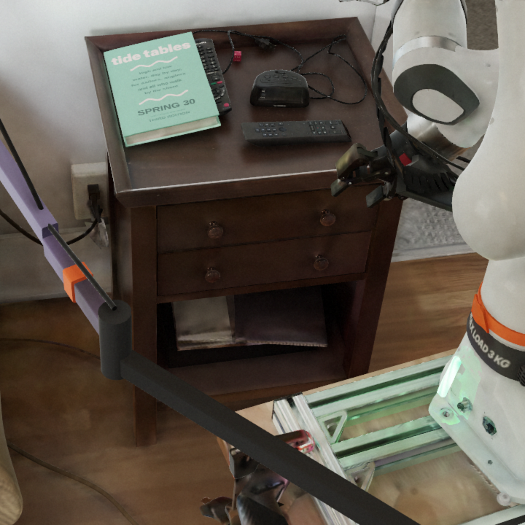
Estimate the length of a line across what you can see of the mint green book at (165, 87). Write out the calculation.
Actual span ≈ 15.8 cm
Opposite edges: (114, 100), (207, 78)
Apparent span = √((207 - 114)² + (100 - 78)²) = 96 px
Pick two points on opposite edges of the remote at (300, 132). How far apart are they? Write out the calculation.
Actual span ≈ 17.6 cm
Opposite edges: (243, 135), (347, 130)
Apparent span = √((347 - 243)² + (135 - 130)²) = 104 px
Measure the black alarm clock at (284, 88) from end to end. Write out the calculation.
Actual span ≈ 9.5 cm
Opposite edges: (251, 88), (308, 88)
Apparent span = 308 - 251 = 57 px
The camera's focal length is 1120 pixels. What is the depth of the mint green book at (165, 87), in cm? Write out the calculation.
Distance from the camera = focal length × actual span / apparent span = 1120 × 15.8 / 96 = 184.3 cm
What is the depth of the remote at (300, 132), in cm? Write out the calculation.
Distance from the camera = focal length × actual span / apparent span = 1120 × 17.6 / 104 = 189.5 cm
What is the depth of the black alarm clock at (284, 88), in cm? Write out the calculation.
Distance from the camera = focal length × actual span / apparent span = 1120 × 9.5 / 57 = 186.7 cm
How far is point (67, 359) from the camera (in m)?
2.35
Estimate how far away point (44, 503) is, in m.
2.10
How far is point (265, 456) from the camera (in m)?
0.84
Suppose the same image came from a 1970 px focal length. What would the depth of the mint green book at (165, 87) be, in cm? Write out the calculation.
Distance from the camera = focal length × actual span / apparent span = 1970 × 15.8 / 96 = 324.2 cm
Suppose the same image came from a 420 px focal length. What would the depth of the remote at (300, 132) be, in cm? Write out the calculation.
Distance from the camera = focal length × actual span / apparent span = 420 × 17.6 / 104 = 71.1 cm
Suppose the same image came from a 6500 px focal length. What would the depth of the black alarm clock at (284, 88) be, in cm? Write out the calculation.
Distance from the camera = focal length × actual span / apparent span = 6500 × 9.5 / 57 = 1083.3 cm
